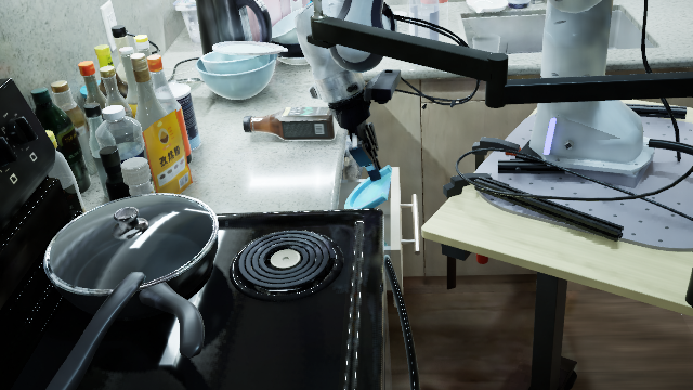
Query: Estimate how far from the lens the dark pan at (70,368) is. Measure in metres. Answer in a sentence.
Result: The estimated depth of the dark pan at (70,368) from the camera is 0.82 m.
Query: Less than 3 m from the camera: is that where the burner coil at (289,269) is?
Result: Yep
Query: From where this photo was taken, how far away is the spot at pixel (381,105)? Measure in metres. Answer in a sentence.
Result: From where the picture was taken, the spot at pixel (381,105) is about 2.02 m away.
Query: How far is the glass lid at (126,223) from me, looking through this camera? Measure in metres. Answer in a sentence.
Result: The picture puts the glass lid at (126,223) at a depth of 1.05 m.
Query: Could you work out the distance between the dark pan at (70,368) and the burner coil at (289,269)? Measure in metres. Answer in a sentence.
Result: The 3D distance between the dark pan at (70,368) and the burner coil at (289,269) comes to 0.38 m.
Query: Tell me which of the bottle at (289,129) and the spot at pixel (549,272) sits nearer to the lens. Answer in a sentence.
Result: When the bottle at (289,129) and the spot at pixel (549,272) are compared by distance to the camera, the closer is the spot at pixel (549,272).
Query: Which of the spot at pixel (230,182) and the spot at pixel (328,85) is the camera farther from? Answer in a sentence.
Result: Of the spot at pixel (230,182) and the spot at pixel (328,85), the one sitting further away is the spot at pixel (230,182).
